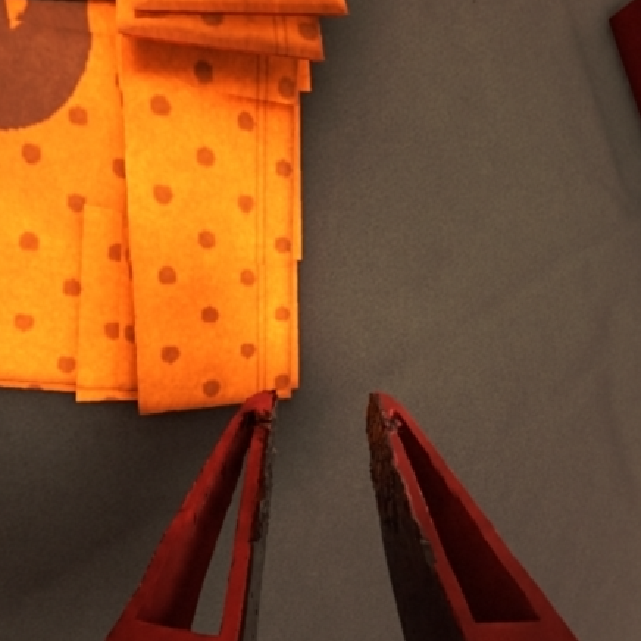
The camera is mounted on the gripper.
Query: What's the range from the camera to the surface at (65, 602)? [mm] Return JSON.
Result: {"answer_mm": 169}
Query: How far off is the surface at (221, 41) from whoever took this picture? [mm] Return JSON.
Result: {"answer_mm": 123}
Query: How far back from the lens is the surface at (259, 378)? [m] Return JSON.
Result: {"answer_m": 0.170}
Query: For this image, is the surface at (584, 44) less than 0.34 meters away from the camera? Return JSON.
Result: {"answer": true}
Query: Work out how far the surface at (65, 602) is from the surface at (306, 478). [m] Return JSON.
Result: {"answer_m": 0.143}
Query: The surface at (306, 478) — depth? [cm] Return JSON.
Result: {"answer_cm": 19.6}
